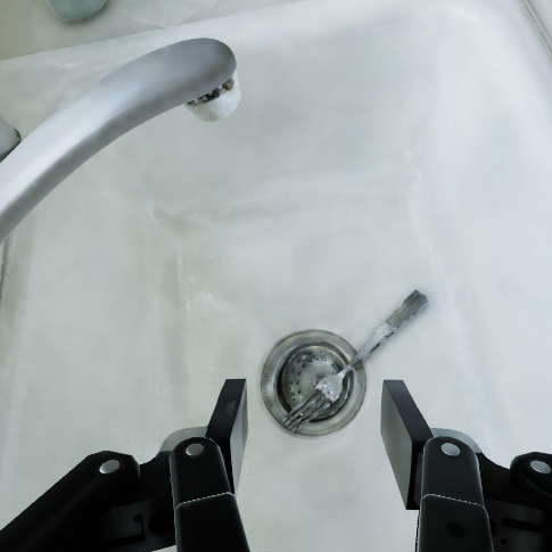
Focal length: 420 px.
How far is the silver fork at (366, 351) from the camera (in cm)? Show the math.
Actual size ≈ 20.2 cm
Edge pixels: (292, 426), (424, 294)
Apparent size = √((424 - 292)² + (426 - 294)²) = 187 px
Distance from the camera = focal length · actual size / apparent size = 420 · 20.2 / 187 = 45.4 cm
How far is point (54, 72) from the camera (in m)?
0.393
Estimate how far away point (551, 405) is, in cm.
32.7
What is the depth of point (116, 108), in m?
0.158
